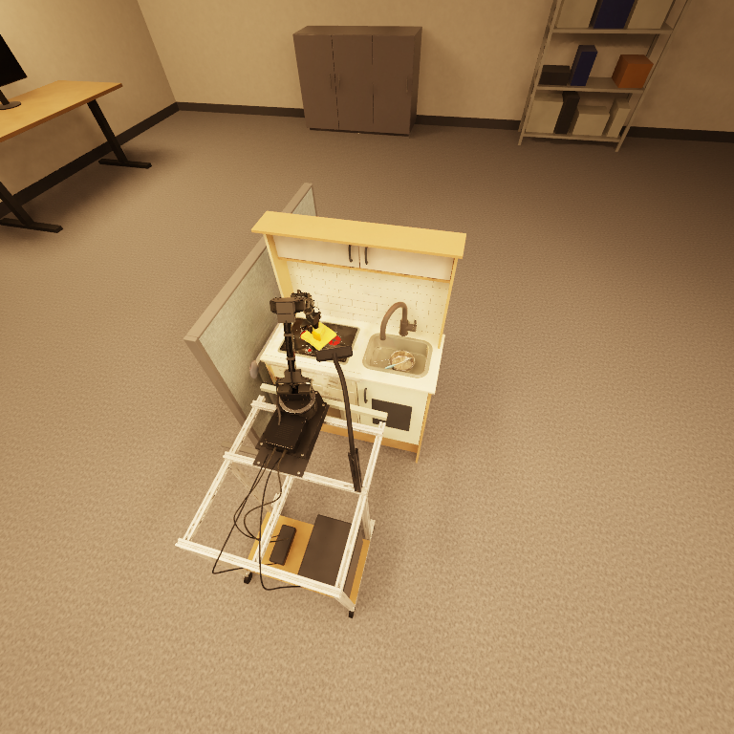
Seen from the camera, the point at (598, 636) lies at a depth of 129 cm.
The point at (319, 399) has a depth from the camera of 116 cm.
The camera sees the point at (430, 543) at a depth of 150 cm.
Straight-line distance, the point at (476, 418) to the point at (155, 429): 172 cm.
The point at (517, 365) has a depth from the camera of 206 cm.
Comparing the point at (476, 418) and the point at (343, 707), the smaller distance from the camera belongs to the point at (343, 707).
